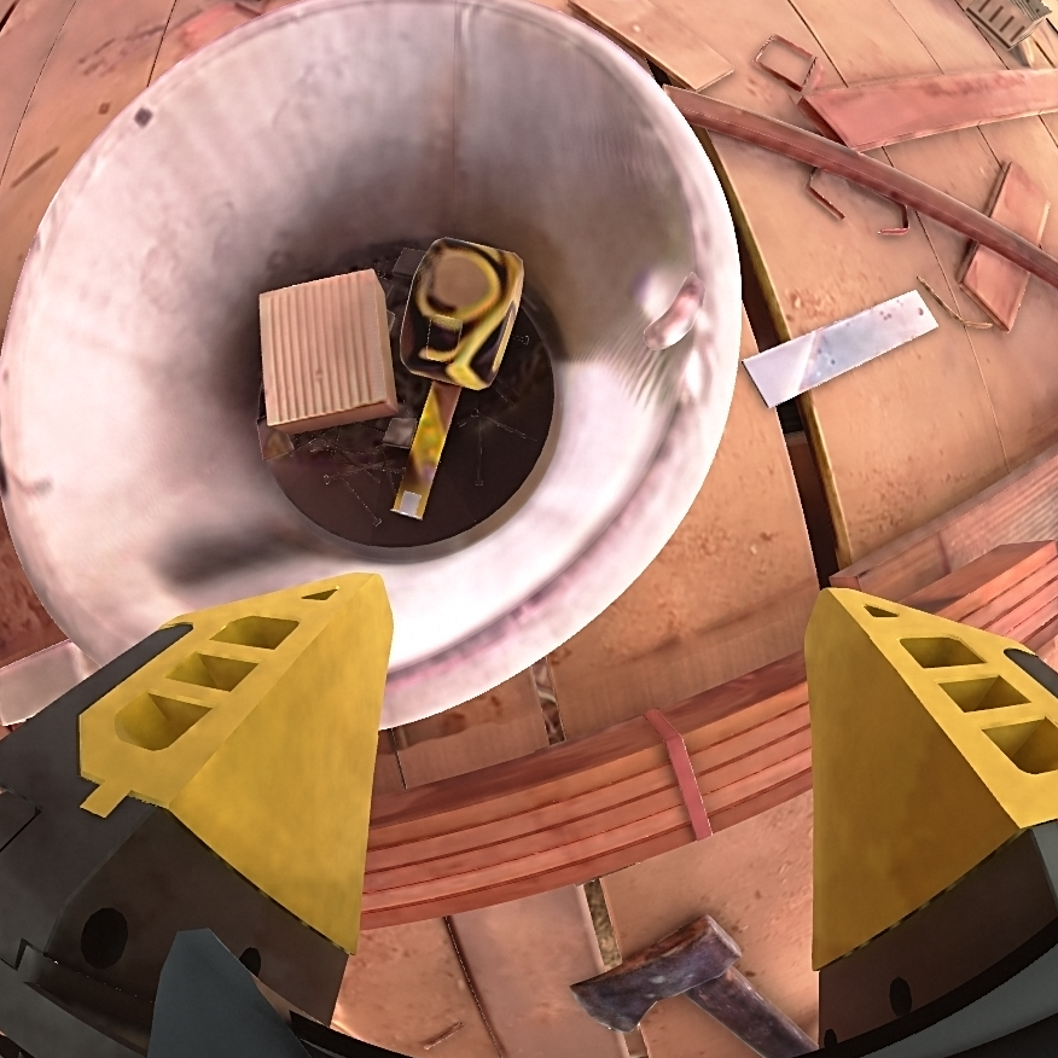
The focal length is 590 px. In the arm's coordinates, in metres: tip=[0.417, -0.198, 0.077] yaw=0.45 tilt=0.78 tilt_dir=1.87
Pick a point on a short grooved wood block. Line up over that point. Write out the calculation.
Short grooved wood block: pixel (315, 327)
Spot straight below the gripper: (567, 594)
Gap right in the image ≈ -0.127 m
Gap up in the image ≈ 0.129 m
Image right, in the arm's axes = (cos(yaw), sin(yaw)) = (cos(0.45), sin(0.45)) = (0.900, 0.435)
Image up, in the arm's axes = (-sin(yaw), cos(yaw)) = (-0.435, 0.900)
Move = gap right · image right + gap up · image up = -0.127 · (0.900, 0.435) + 0.129 · (-0.435, 0.900) = (-0.170, 0.061) m
New position = tip + move = (0.417, -0.198) + (-0.170, 0.061) = (0.247, -0.137) m
Distance to move = √((-0.170)² + 0.061²) = 0.181 m
Already lined up (within 0.02 m)? 0.181 ≥ 0.02, so no
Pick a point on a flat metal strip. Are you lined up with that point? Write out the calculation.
Flat metal strip: pixel (861, 335)
Spot straight below the gripper: (567, 594)
Gap right in the image ≈ 0.243 m
Gap up in the image ≈ 0.195 m
Image right, in the arm's axes = (cos(yaw), sin(yaw)) = (cos(0.45), sin(0.45)) = (0.900, 0.435)
Image up, in the arm's axes = (-sin(yaw), cos(yaw)) = (-0.435, 0.900)
Move = gap right · image right + gap up · image up = 0.243 · (0.900, 0.435) + 0.195 · (-0.435, 0.900) = (0.134, 0.281) m
New position = tip + move = (0.417, -0.198) + (0.134, 0.281) = (0.551, 0.083) m
Distance to move = √(0.134² + 0.281²) = 0.311 m
Lined up (within 0.02 m)? 0.311 ≥ 0.02, so no
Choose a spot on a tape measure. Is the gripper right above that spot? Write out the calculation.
Tape measure: pixel (465, 336)
Spot straight below the gripper: (567, 594)
Gap right in the image ≈ -0.044 m
Gap up in the image ≈ 0.123 m
Image right, in the arm's axes = (cos(yaw), sin(yaw)) = (cos(0.45), sin(0.45)) = (0.900, 0.435)
Image up, in the arm's axes = (-sin(yaw), cos(yaw)) = (-0.435, 0.900)
Move = gap right · image right + gap up · image up = -0.044 · (0.900, 0.435) + 0.123 · (-0.435, 0.900) = (-0.093, 0.092) m
New position = tip + move = (0.417, -0.198) + (-0.093, 0.092) = (0.324, -0.106) m
Distance to move = √((-0.093)² + 0.092²) = 0.131 m
Lined up (within 0.02 m)? 0.131 ≥ 0.02, so no
